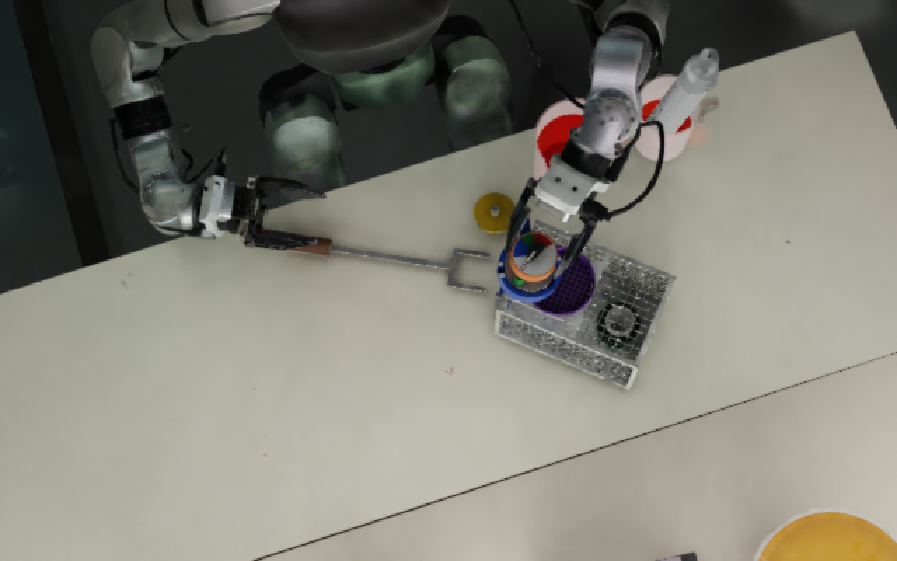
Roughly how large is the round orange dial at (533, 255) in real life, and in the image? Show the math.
True span ≈ 5.3 cm
Edge pixels: (533, 231), (533, 281)
Span in the image = 281 - 231 = 50 px
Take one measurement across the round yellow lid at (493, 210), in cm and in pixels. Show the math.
True span ≈ 4.9 cm
Edge pixels: (486, 231), (499, 193)
Span in the image = √((499 - 486)² + (231 - 193)²) = 40 px
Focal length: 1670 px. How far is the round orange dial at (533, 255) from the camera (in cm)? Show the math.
Distance from the camera = focal length × true span / span in the image = 1670 × 5.3 / 50 = 177.0 cm
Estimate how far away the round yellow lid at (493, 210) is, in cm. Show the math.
Distance from the camera = focal length × true span / span in the image = 1670 × 4.9 / 40 = 204.6 cm
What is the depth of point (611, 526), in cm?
188.5
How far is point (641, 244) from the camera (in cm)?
198.6
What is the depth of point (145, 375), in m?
1.94
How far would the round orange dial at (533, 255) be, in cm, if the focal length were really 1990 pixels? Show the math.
Distance from the camera = focal length × true span / span in the image = 1990 × 5.3 / 50 = 210.9 cm
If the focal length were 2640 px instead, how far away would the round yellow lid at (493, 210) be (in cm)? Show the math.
Distance from the camera = focal length × true span / span in the image = 2640 × 4.9 / 40 = 323.4 cm
